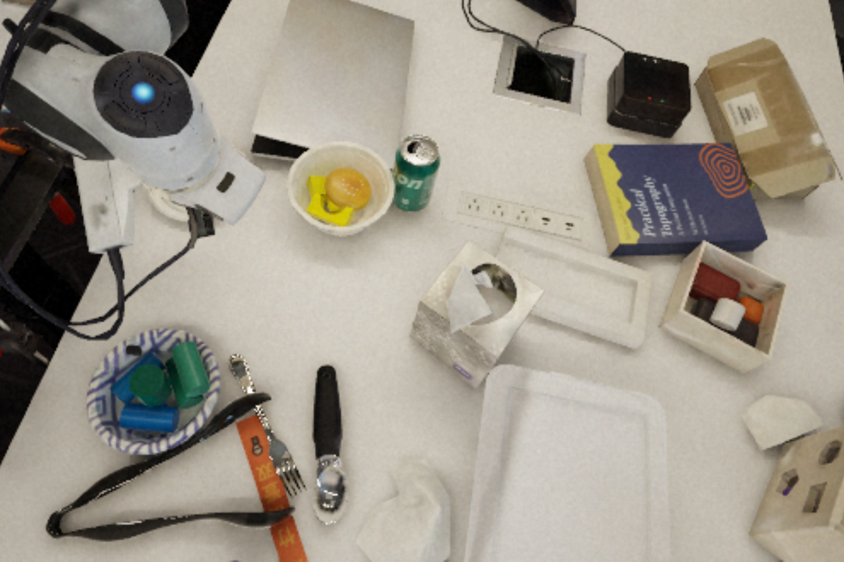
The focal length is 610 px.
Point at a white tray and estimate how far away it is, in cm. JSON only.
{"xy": [583, 305], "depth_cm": 86.9}
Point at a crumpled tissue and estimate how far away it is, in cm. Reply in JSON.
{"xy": [398, 521], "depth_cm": 68.2}
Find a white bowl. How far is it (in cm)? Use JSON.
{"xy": [326, 160], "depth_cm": 92.0}
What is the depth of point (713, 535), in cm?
74.0
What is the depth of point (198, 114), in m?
0.490
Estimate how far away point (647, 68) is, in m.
1.046
